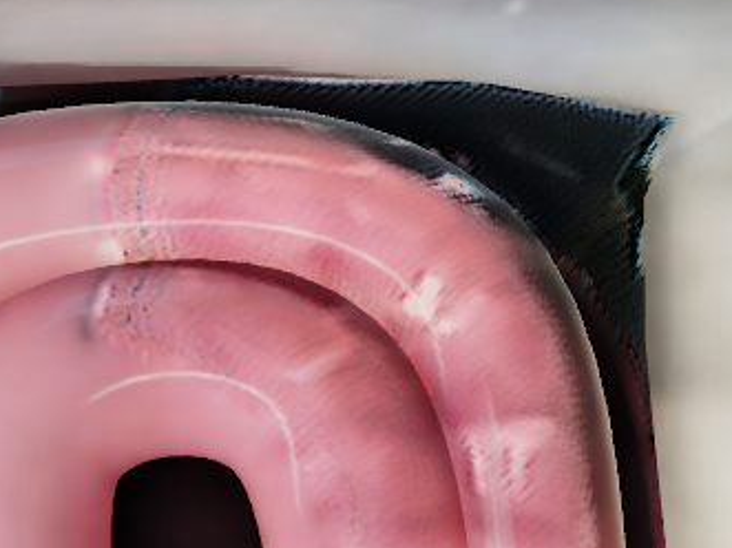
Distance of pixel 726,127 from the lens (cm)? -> 27.3 cm
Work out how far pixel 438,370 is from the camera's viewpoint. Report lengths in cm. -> 25.3 cm
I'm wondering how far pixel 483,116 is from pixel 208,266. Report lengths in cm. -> 4.6 cm
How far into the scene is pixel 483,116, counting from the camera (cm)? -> 27.0 cm
